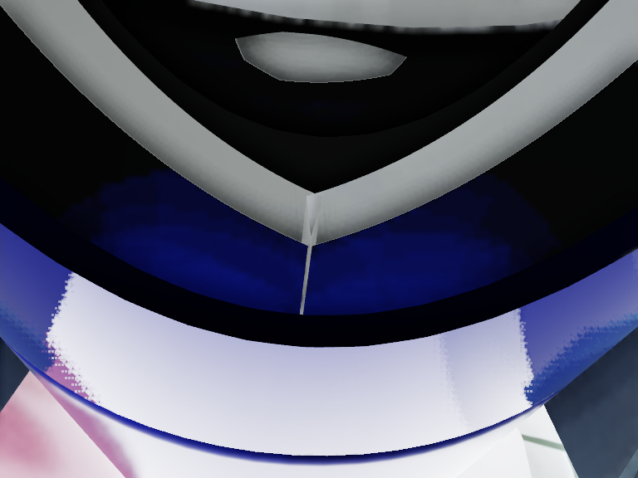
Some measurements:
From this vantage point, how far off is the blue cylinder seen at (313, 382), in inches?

0.8 in from the camera.

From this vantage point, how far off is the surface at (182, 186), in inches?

0.7 in from the camera.

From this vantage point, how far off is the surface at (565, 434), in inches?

2.2 in from the camera.

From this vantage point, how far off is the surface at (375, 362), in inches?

0.7 in from the camera.

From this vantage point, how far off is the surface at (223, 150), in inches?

0.7 in from the camera.

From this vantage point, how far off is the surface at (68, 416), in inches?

5.8 in from the camera.

